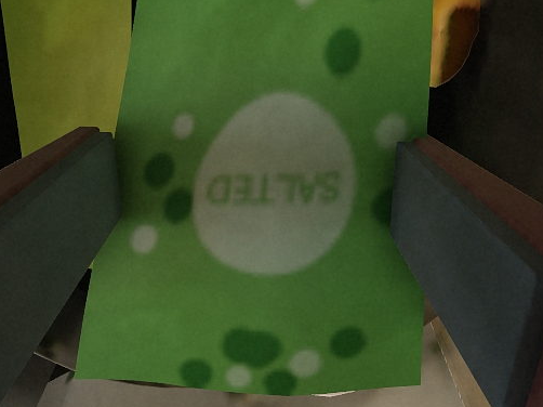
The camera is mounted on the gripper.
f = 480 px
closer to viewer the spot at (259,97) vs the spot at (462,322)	The spot at (462,322)
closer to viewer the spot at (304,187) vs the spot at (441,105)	The spot at (304,187)
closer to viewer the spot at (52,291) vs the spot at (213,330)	The spot at (52,291)
